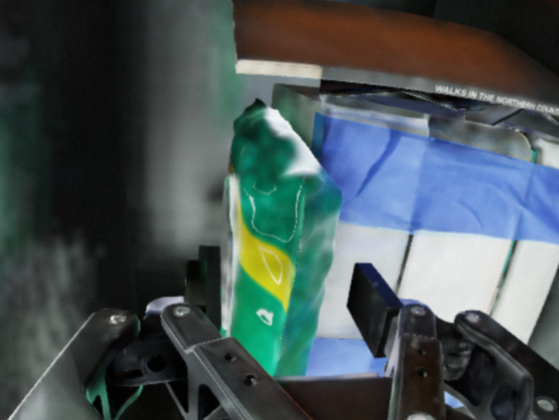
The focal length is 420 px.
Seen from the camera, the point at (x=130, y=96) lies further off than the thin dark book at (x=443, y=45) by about 0.20 metres.
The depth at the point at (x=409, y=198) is 0.21 metres.
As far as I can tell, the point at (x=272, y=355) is 0.17 metres from the camera.
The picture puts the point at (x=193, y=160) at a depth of 0.49 metres.
